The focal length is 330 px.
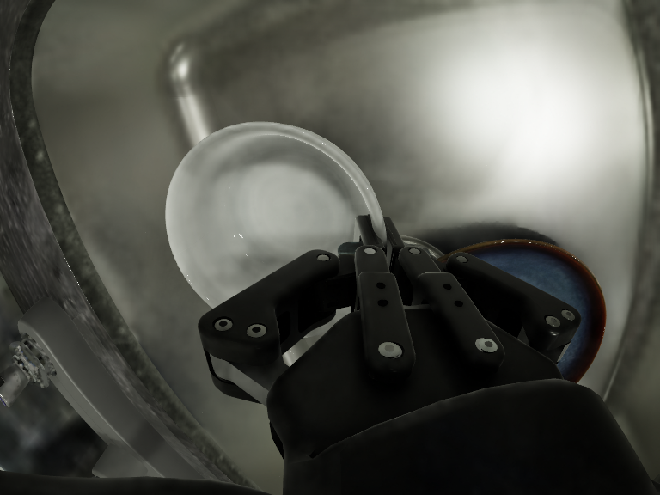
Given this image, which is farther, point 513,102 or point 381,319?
point 513,102

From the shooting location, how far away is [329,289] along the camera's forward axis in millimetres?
120

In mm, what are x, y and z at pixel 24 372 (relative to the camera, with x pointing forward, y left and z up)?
(118, 174, -71)

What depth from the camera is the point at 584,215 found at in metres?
0.201

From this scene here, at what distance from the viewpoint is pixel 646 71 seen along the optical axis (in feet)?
0.445

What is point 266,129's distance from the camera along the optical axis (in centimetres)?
13.0

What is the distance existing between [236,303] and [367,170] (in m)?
0.161

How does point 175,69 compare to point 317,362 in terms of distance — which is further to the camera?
point 175,69

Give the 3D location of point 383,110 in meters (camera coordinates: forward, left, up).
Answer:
(0.204, -0.036, 0.092)

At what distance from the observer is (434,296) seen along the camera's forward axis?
0.095 meters

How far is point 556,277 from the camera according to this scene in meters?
0.216

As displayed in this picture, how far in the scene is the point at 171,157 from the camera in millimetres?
213

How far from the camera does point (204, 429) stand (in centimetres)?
19.1

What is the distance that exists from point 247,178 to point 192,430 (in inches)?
6.61

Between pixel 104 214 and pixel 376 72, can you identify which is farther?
pixel 376 72

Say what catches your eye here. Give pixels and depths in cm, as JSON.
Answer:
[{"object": "faucet handle", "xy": [14, 380], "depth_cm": 11.0}]

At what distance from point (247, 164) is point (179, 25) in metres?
0.122

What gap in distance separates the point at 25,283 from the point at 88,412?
0.095m
